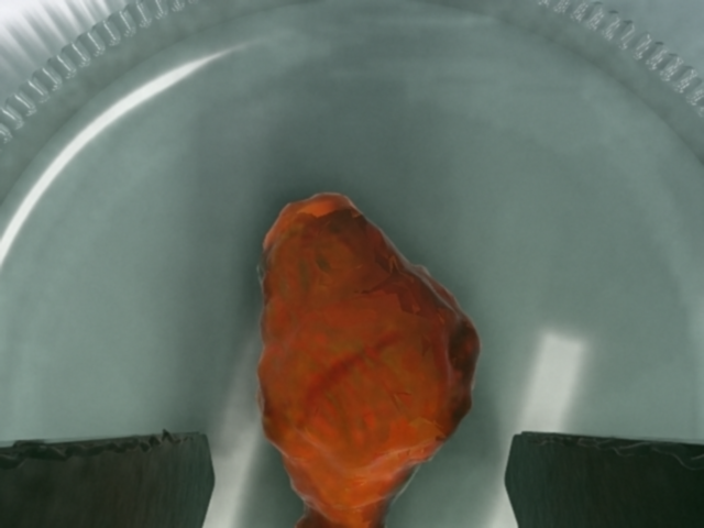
Question: From the camera's point of view, is the surface at (x=662, y=119) or the surface at (x=359, y=224) farther away?
A: the surface at (x=662, y=119)
B: the surface at (x=359, y=224)
Answer: A: the surface at (x=662, y=119)

Question: Let me know the depth of the orange chicken drumstick at (x=349, y=425).
A: 70 millimeters
B: 137 millimeters
C: 36 millimeters
Answer: A: 70 millimeters

Question: which one is more distant the surface at (x=359, y=413) or the surface at (x=464, y=460)
A: the surface at (x=359, y=413)
B: the surface at (x=464, y=460)
Answer: B: the surface at (x=464, y=460)

Question: depth of the surface at (x=605, y=26)
A: 202 millimeters
B: 95 millimeters
Answer: B: 95 millimeters

Question: please estimate depth for the surface at (x=411, y=492)
A: 71 millimeters
B: 50 millimeters
C: 101 millimeters
Answer: C: 101 millimeters

Question: What is the Euclidean distance between the orange chicken drumstick at (x=349, y=425) and the surface at (x=359, y=224)?
A: 16 millimeters
B: 29 millimeters
Answer: B: 29 millimeters

